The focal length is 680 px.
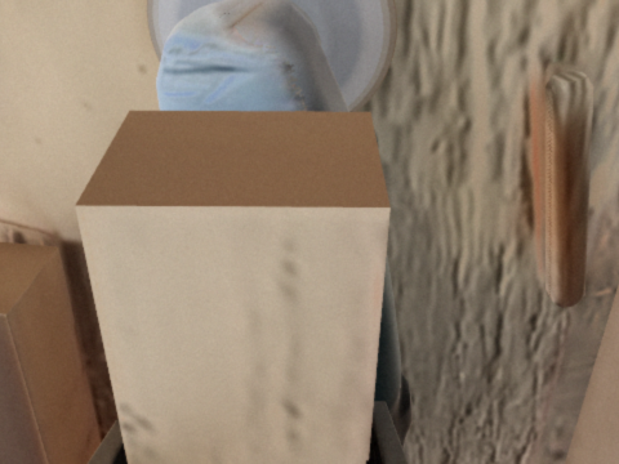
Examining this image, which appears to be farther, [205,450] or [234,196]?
[205,450]

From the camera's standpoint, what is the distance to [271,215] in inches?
4.50

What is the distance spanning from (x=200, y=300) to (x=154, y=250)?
13 millimetres

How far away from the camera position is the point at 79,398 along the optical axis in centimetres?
36.5

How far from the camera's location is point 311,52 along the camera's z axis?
0.659 feet

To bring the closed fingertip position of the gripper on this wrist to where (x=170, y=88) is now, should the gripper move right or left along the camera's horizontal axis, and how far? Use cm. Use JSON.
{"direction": "left", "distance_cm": 2.6}

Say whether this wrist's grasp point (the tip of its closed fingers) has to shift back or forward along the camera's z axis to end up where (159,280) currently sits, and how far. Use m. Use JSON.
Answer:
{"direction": "back", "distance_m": 0.056}

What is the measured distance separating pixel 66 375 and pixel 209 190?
266 millimetres

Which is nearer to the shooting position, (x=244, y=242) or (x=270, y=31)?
(x=244, y=242)

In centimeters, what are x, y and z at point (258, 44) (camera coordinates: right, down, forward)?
(-1.4, -5.2, 18.8)

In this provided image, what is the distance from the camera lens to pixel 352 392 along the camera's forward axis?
0.137 m

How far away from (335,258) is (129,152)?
0.149 ft

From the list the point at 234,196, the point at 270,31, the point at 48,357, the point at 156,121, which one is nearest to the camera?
the point at 234,196

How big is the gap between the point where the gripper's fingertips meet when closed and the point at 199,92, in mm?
97

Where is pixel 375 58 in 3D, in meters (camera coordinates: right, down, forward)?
(0.025, -0.066, 0.256)

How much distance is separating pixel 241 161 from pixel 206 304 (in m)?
0.027

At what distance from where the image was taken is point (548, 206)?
0.284 m

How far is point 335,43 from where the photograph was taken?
0.250 metres

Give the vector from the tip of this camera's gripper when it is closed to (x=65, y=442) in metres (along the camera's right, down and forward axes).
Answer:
(-0.114, 0.056, 0.175)

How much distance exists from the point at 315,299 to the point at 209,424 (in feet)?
0.130

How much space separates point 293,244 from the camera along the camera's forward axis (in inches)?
4.62

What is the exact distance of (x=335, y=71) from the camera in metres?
0.258

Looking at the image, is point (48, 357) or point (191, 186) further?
point (48, 357)

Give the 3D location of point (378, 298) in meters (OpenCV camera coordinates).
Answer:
(0.013, 0.012, 0.124)

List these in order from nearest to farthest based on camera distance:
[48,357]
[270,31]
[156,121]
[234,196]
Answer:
[234,196] < [156,121] < [270,31] < [48,357]

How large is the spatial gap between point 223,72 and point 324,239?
0.296ft

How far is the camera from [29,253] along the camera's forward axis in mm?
321
